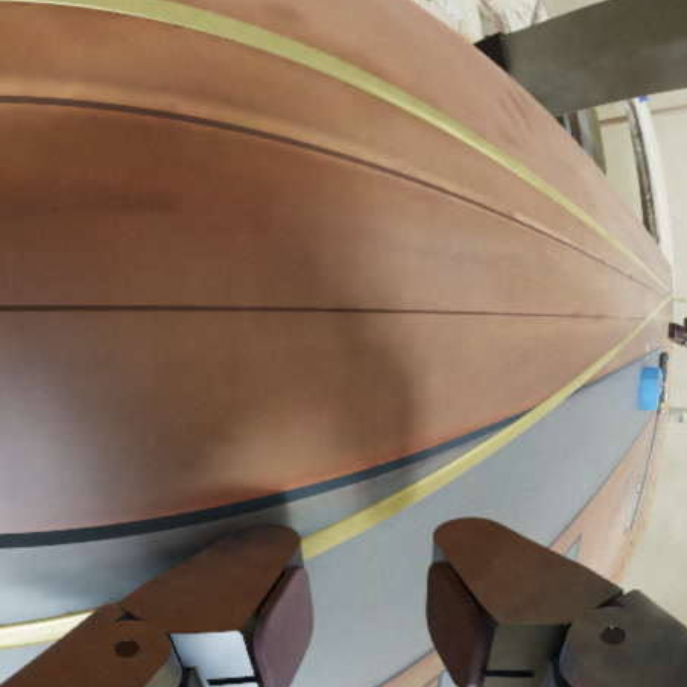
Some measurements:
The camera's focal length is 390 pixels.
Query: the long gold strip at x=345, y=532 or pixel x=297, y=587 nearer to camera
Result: pixel x=297, y=587
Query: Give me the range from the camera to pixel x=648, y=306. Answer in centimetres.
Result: 49.9 centimeters
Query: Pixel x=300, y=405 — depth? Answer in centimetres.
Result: 11.6 centimeters
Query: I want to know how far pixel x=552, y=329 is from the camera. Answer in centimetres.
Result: 22.6 centimeters
